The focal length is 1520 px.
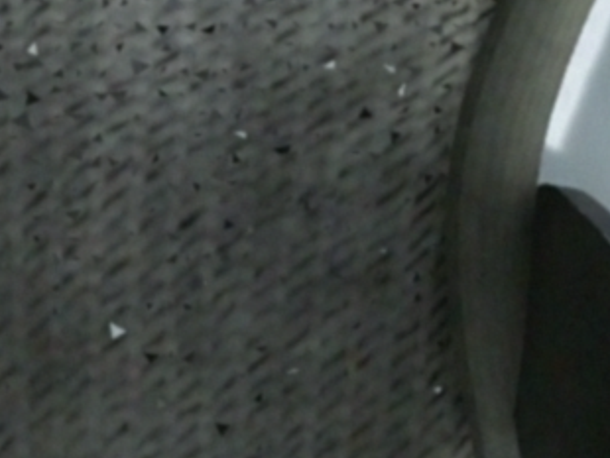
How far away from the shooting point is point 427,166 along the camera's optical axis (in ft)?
0.463

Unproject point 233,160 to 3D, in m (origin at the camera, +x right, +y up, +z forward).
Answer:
(-0.006, 0.006, 0.137)

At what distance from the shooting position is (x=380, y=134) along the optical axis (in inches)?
5.47

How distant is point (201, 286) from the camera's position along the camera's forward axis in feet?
0.465

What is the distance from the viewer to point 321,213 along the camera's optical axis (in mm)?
141

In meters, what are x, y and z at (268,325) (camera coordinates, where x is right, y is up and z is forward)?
(-0.003, -0.009, 0.145)

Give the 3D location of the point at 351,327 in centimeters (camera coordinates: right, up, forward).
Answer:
(0.4, -0.9, 14.6)

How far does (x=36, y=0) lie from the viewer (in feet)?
0.420

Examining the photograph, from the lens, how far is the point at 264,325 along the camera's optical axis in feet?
0.475

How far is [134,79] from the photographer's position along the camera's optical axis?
0.132 meters

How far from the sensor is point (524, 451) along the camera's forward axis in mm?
146

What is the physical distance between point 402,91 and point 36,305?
0.039 meters

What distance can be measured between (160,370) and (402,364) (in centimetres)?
2.3

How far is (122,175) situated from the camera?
0.136m
